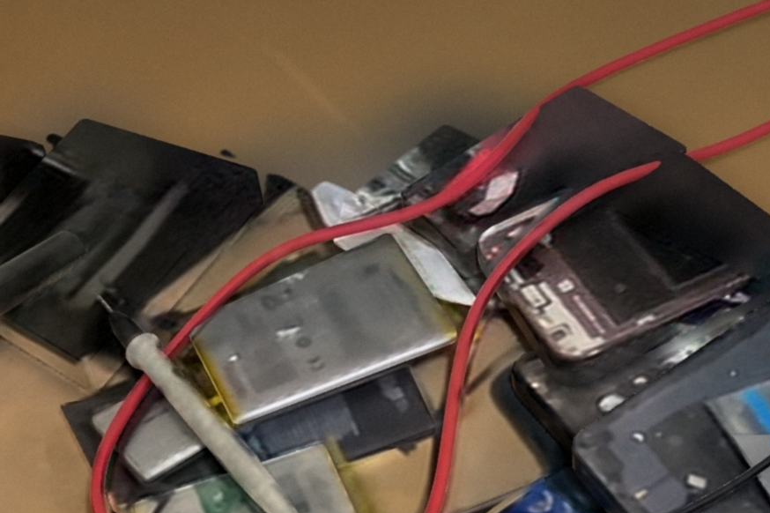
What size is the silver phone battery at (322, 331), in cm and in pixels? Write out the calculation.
Actual size ≈ 9.0 cm
Edge pixels: (212, 381), (426, 284)
Apparent size = sqrt((426 - 212)^2 + (381 - 284)^2) = 235 px
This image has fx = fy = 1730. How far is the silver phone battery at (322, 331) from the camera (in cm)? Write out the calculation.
Depth = focal length * actual size / apparent size = 1730 * 9.0 / 235 = 66.3 cm
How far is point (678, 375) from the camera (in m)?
0.58
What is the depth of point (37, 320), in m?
0.66
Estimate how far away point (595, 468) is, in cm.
56.3
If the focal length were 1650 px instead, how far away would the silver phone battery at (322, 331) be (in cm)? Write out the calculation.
Depth = focal length * actual size / apparent size = 1650 * 9.0 / 235 = 63.2 cm
